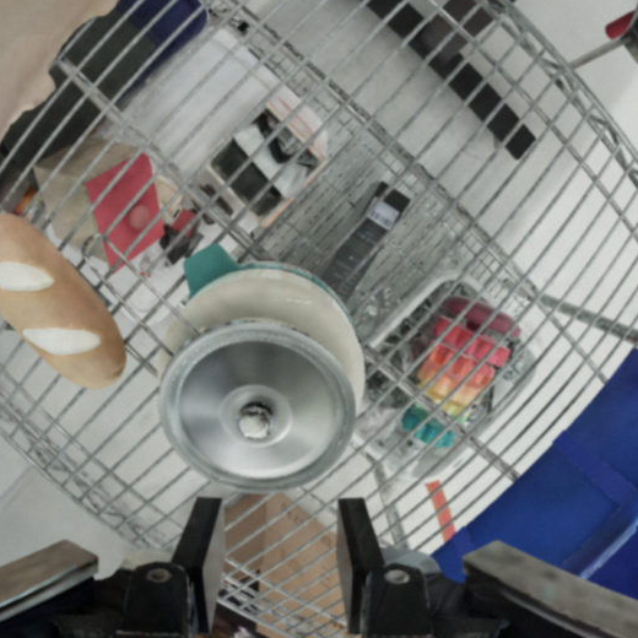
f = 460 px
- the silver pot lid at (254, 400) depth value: 22.2cm.
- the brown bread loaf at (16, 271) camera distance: 23.6cm.
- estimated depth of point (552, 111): 95.4cm.
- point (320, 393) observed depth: 22.5cm.
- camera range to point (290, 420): 22.6cm.
